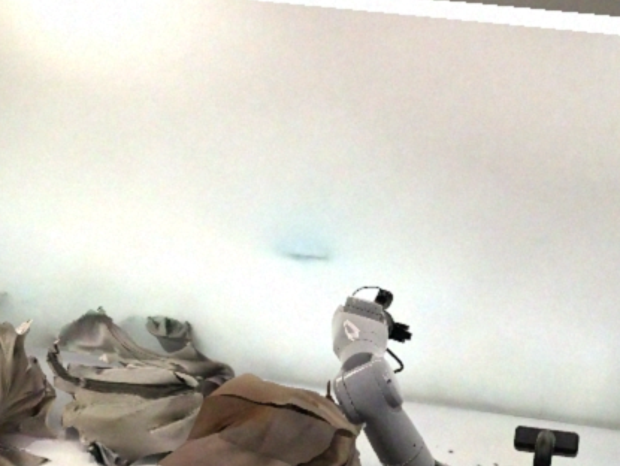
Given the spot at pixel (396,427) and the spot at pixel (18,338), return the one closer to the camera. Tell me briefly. The spot at pixel (396,427) is nearer.
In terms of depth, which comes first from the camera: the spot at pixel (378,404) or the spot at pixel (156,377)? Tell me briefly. The spot at pixel (378,404) sits closer.
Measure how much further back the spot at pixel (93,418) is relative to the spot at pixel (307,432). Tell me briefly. It's 0.61 meters farther away.
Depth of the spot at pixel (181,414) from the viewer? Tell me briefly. Looks like 4.29 meters.
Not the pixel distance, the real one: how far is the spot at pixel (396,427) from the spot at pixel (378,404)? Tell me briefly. Around 0.06 meters, point to point.
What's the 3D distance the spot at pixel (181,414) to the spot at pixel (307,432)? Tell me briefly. About 0.64 meters apart.
